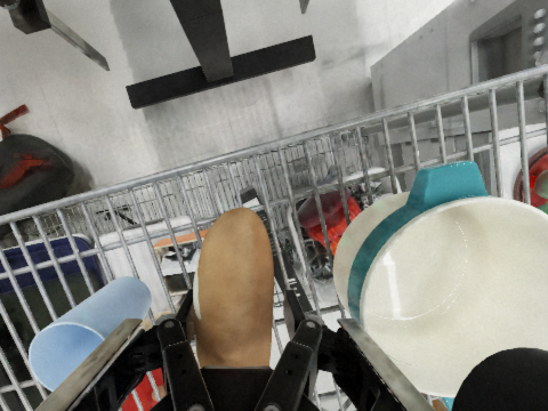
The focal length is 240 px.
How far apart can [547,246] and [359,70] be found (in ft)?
2.916

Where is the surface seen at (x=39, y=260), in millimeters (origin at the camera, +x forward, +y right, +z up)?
(536, -605, -142)

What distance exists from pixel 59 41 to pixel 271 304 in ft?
3.717

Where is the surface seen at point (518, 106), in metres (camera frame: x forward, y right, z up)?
(0.201, 0.177, 0.073)

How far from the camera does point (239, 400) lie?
0.293 feet

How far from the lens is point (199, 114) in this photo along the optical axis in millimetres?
837

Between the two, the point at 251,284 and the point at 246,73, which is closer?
the point at 251,284

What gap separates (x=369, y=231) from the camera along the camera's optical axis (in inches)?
6.38

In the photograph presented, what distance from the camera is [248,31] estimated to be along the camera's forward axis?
813 mm

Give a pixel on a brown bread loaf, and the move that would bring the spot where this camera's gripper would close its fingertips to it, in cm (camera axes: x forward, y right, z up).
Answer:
(225, 325), offset (-4.3, -0.3, -0.1)

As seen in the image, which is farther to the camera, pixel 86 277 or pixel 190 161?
pixel 190 161

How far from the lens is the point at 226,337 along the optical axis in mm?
136

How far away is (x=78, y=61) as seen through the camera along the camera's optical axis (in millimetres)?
751

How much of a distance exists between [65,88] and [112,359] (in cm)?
106.4

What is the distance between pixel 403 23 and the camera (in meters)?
0.879

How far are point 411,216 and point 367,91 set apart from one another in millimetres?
898

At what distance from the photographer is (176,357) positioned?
0.098m

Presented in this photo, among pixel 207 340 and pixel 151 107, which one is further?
pixel 151 107
